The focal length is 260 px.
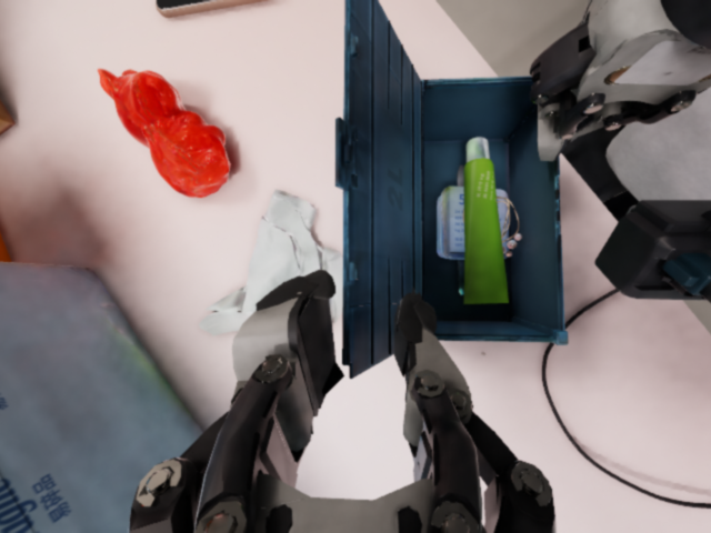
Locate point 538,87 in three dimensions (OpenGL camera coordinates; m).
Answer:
(0.104, 0.101, -0.137)

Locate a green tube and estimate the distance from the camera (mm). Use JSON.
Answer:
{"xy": [479, 250], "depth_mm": 230}

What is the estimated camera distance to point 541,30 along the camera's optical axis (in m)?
0.98

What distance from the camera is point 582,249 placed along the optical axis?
25.8 cm

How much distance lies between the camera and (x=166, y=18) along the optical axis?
1.146ft

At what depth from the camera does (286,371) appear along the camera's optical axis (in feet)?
0.25

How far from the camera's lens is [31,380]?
229 mm

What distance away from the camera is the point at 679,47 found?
0.303ft

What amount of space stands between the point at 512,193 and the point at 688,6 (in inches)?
7.50

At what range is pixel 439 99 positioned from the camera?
0.22 meters

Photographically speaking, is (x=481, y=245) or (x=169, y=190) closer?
(x=481, y=245)

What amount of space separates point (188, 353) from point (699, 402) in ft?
1.79

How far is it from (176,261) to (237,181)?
0.12 m

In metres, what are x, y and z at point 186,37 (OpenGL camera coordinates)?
(-0.202, 0.280, -0.344)

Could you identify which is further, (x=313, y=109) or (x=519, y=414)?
(x=313, y=109)

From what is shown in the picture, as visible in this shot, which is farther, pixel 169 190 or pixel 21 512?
pixel 169 190

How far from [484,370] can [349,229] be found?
0.797 feet

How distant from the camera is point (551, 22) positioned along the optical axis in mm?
979

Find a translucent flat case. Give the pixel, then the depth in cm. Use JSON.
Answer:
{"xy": [449, 228], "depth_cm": 24.3}
